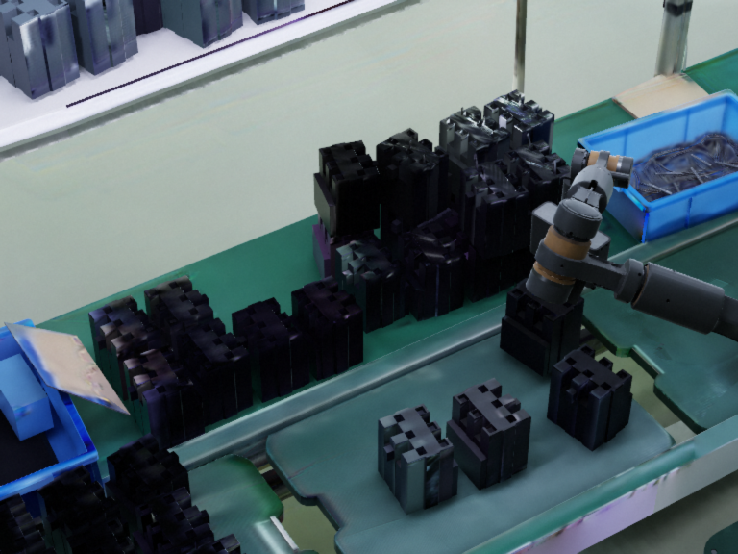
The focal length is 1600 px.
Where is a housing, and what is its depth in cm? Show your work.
Pixel: (150, 390)
Edges: (142, 353), (181, 444)
Size in pixels = sqrt((181 - 142)^2 + (444 - 353)^2) = 99 px
True size: about 16.7 cm
Distance from the camera = focal length * true size / size in pixels = 1600 * 16.7 / 99 = 269.9 cm
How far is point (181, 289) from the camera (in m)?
2.786
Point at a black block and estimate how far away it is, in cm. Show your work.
Pixel: (501, 450)
Edges: (465, 389), (513, 475)
Size in pixels = sqrt((513 - 465)^2 + (475 - 389)^2) = 98 px
True size: about 16.7 cm
Distance from the camera = focal length * true size / size in pixels = 1600 * 16.7 / 98 = 272.7 cm
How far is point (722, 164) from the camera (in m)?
3.213
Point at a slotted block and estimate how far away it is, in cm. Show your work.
Pixel: (584, 399)
Edges: (564, 429), (612, 364)
Size in pixels = sqrt((612 - 564)^2 + (429 - 364)^2) = 81 px
True size: about 14.3 cm
Distance from the camera = focal length * true size / size in pixels = 1600 * 14.3 / 81 = 282.5 cm
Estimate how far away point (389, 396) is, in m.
2.779
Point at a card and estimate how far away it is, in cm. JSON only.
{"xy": [66, 355], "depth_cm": 268.7}
